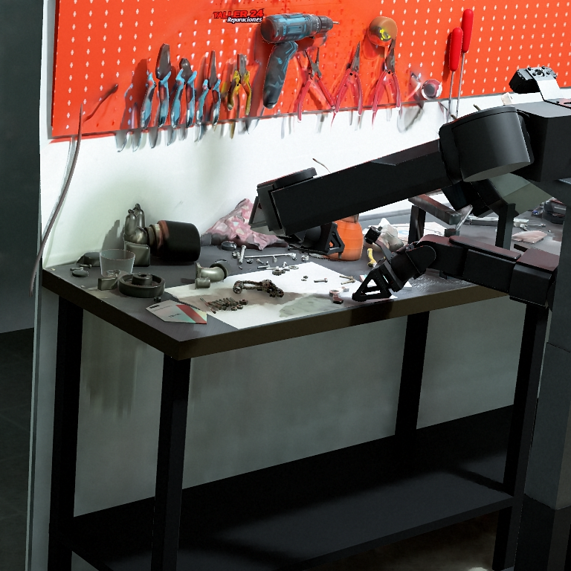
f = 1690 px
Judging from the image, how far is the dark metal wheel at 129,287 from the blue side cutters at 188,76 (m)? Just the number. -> 0.50
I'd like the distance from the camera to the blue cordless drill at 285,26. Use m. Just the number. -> 3.72
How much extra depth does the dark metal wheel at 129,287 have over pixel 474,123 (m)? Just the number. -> 0.54
